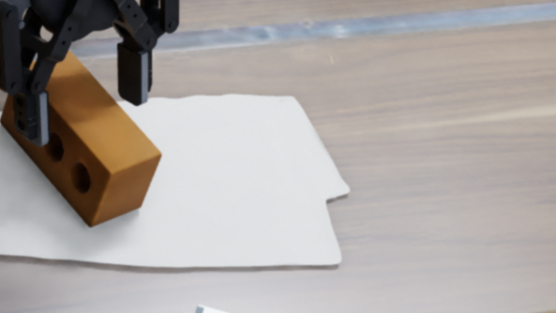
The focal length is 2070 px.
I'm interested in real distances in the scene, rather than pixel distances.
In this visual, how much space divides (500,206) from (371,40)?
165mm

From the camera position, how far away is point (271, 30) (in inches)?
58.22

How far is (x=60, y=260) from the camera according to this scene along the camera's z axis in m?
1.271

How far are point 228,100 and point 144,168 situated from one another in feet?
0.489

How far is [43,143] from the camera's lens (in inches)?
49.57

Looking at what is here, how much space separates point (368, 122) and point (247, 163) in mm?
113

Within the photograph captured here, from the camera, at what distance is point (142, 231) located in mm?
1304

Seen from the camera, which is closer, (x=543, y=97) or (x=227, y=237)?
(x=227, y=237)

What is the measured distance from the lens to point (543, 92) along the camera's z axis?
1527mm

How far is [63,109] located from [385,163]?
0.255 meters

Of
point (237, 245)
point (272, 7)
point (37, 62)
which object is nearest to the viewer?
point (37, 62)

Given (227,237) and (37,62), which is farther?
(227,237)

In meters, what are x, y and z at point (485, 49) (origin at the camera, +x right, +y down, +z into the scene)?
(0.154, -0.080, 1.540)

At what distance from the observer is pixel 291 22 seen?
149.1 cm

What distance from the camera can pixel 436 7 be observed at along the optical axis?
1555 mm

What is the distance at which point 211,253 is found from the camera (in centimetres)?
131.0

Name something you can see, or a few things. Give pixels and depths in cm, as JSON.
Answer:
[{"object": "white cloth", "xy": [262, 159], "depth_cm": 138.2}]

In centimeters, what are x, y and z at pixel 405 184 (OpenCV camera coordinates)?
(8.7, 1.9, 141.5)
